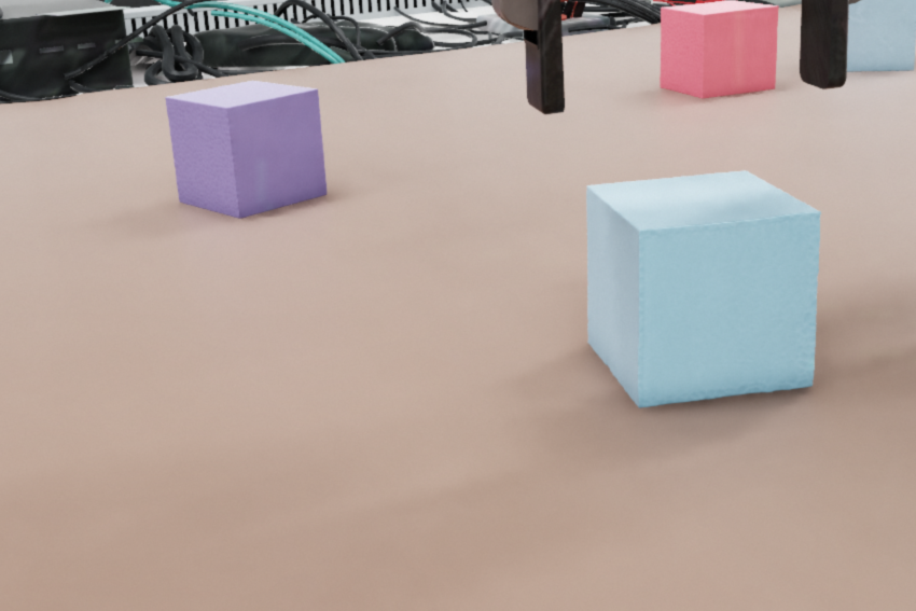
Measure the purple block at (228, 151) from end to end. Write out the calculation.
Real span ≈ 8.3 cm
Edge pixels: (173, 159), (321, 139)
Apparent span = √((321 - 173)² + (159 - 139)²) = 149 px
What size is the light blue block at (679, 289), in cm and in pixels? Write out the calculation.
Real span ≈ 8.0 cm
Edge pixels: (587, 290), (816, 288)
Apparent span = √((816 - 587)² + (290 - 288)²) = 229 px
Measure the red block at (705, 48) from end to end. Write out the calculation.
Real span ≈ 8.4 cm
Edge pixels: (660, 48), (776, 50)
Apparent span = √((776 - 660)² + (50 - 48)²) = 116 px
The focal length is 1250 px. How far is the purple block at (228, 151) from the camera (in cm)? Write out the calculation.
Depth = focal length × real span / apparent span = 1250 × 8.3 / 149 = 69.6 cm
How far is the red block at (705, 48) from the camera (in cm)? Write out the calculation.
Depth = focal length × real span / apparent span = 1250 × 8.4 / 116 = 90.5 cm
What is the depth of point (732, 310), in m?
0.40
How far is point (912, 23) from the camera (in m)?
0.93
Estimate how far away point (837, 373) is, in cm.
42.0
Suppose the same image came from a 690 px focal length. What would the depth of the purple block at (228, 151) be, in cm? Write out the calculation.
Depth = focal length × real span / apparent span = 690 × 8.3 / 149 = 38.4 cm
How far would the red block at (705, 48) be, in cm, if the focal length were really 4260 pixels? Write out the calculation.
Depth = focal length × real span / apparent span = 4260 × 8.4 / 116 = 308.5 cm
